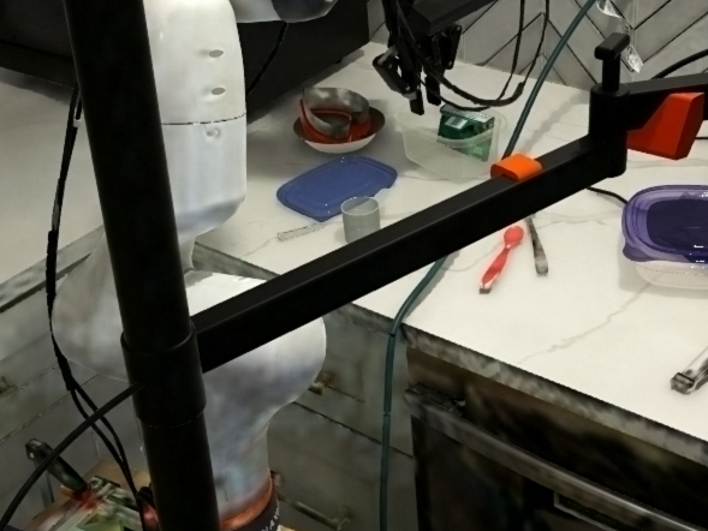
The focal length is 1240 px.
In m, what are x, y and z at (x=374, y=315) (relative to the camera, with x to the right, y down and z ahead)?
(0.023, 0.058, 1.437)

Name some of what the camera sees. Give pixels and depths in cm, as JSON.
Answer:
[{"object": "purple lid", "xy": [665, 238], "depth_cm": 143.1}]

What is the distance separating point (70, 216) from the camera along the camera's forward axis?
1687 millimetres

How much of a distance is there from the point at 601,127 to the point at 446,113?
1022mm

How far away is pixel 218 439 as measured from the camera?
3.551ft

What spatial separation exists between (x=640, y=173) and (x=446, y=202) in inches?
40.85

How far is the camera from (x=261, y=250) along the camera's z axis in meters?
1.57

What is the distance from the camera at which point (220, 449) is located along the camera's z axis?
3.589ft

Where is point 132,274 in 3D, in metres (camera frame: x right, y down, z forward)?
(-0.099, 0.004, 0.553)

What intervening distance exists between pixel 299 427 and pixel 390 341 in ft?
1.11

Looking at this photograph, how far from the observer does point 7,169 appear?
182.5 centimetres

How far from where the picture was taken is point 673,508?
4.271 feet

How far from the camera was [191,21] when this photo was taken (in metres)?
0.98

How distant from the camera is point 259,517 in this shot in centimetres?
116.5

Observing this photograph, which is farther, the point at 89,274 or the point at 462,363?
the point at 462,363

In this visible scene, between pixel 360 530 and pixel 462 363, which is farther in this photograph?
pixel 360 530

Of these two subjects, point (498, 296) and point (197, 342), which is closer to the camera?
point (197, 342)

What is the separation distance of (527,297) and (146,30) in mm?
976
